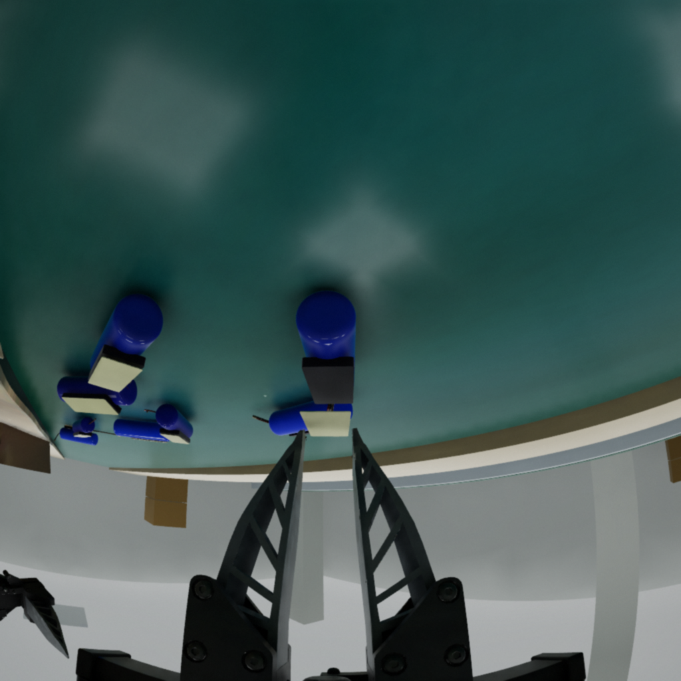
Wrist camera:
depth of the spot at pixel column 651, row 342
No need to be exact. Spell it out.
Fourteen centimetres
depth of the spot at pixel column 611, row 310
No need to be exact. Spell it out.
Eleven centimetres
depth of the spot at pixel column 288, row 206
No need to be exact. Spell it out.
Seven centimetres
depth of the spot at pixel column 286, row 429
No need to be exact. Spell it out.
Twenty-two centimetres
depth of the spot at pixel column 425, row 590
No need to be exact. Spell it out.
Seven centimetres
